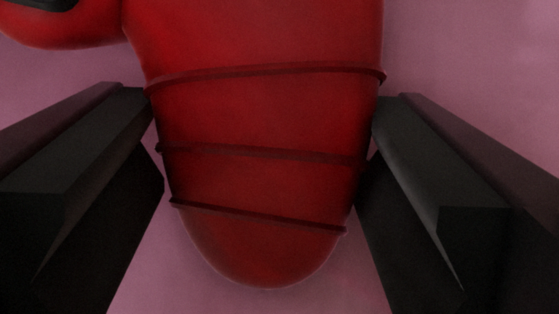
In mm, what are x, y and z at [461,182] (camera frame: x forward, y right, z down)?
(64, 21, 3)

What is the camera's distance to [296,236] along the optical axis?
97 mm

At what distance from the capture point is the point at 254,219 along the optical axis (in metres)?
0.094

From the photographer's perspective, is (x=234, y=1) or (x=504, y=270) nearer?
(x=504, y=270)

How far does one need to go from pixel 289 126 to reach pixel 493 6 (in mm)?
85

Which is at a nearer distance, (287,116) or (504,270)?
(504,270)

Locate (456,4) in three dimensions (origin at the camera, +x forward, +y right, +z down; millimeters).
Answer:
(145, 46, -40)

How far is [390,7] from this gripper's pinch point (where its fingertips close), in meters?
0.061

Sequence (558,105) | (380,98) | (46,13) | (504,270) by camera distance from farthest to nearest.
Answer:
(558,105) > (380,98) > (46,13) > (504,270)

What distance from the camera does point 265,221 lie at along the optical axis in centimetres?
9.4

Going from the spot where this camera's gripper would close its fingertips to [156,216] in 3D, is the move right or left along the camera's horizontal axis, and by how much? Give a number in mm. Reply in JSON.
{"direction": "left", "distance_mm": 30}

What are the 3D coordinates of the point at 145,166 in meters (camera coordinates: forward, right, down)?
(0.106, -0.026, 0.002)

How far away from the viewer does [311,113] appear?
88 millimetres

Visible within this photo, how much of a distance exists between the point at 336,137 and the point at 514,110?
0.075m

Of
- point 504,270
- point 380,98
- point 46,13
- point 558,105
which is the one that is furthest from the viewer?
point 558,105

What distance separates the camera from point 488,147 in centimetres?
7.4

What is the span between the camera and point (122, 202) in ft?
0.293

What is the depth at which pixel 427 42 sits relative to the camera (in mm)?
146

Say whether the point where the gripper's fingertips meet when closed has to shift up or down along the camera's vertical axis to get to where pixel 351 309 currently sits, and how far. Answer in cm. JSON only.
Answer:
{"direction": "down", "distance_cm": 4.3}

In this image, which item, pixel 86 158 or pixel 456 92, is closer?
pixel 86 158

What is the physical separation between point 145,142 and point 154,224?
0.076ft

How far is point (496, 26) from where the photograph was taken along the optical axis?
0.144 m

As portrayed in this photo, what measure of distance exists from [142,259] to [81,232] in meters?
0.082

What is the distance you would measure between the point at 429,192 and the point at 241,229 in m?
0.044

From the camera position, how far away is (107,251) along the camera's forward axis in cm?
7.8

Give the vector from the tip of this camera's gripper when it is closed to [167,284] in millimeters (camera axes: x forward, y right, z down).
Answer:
(42, -27, 38)

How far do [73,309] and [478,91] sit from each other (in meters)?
0.116
